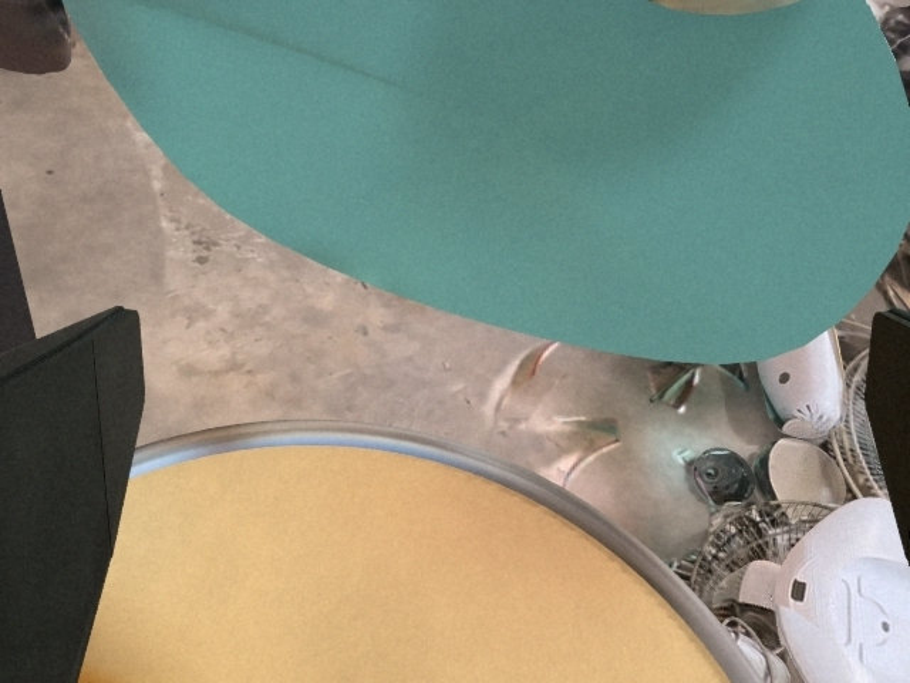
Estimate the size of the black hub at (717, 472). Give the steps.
Actual span ≈ 7.4 cm
Opposite edges: (700, 455), (745, 500)
Span in pixels = √((745 - 700)² + (500 - 455)²) = 64 px
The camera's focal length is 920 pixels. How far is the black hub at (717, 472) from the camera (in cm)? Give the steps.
Depth = focal length × actual span / span in pixels = 920 × 7.4 / 64 = 106.4 cm
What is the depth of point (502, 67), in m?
0.224
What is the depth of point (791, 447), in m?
1.142
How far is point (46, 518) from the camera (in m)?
0.086
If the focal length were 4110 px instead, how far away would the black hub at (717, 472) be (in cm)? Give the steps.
Depth = focal length × actual span / span in pixels = 4110 × 7.4 / 64 = 475.2 cm
